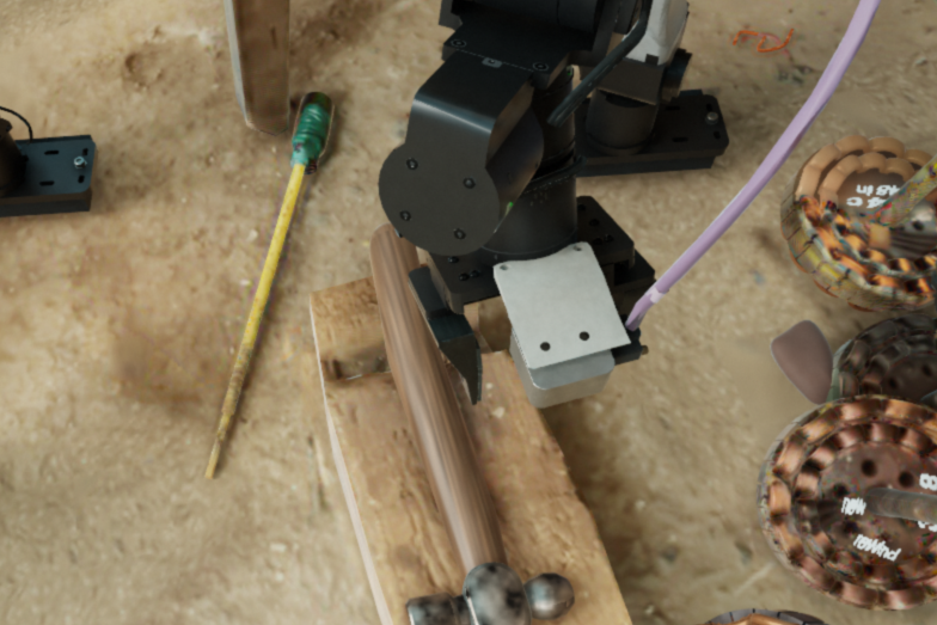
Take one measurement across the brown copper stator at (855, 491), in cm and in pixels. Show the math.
Actual size ~ 15.7 cm
Edges: (855, 395), (855, 606)
Apparent size = 606 - 395 = 211 px
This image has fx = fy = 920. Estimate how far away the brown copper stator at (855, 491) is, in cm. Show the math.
Distance from the camera = focal length * actual size / apparent size = 920 * 15.7 / 211 = 68.5 cm
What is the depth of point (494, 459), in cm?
66.9
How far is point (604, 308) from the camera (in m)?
0.460
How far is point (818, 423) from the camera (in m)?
0.696
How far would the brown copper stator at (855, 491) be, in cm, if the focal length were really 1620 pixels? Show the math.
Distance from the camera = focal length * actual size / apparent size = 1620 * 15.7 / 211 = 120.5 cm
